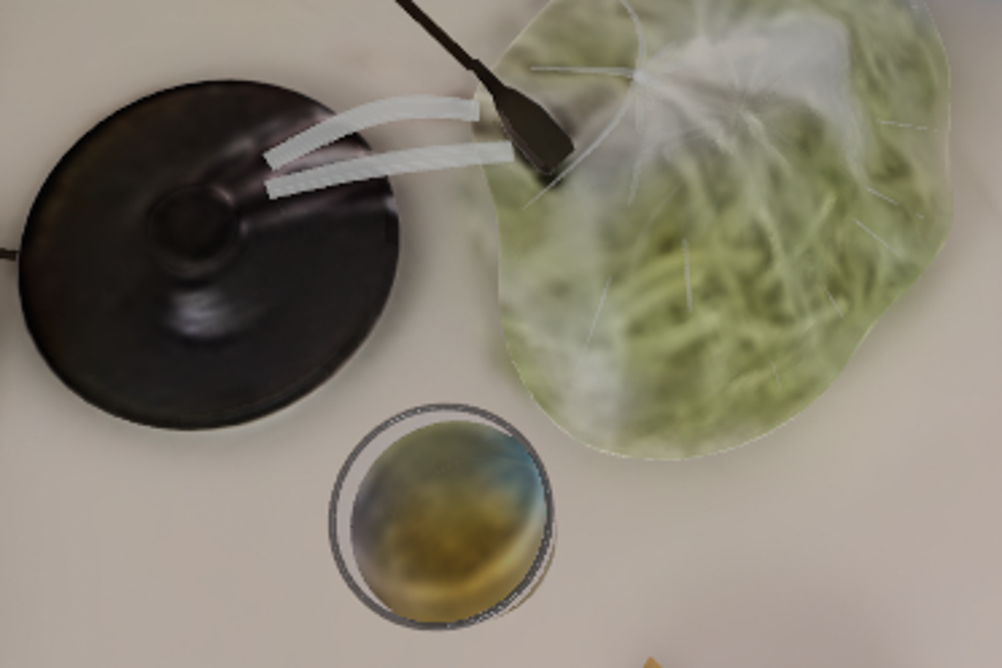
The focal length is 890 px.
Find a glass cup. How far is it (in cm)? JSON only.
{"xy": [472, 548], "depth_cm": 29.1}
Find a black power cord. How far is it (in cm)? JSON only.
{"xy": [542, 157], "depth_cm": 34.0}
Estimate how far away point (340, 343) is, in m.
0.359
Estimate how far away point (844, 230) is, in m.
0.354
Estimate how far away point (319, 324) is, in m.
0.360
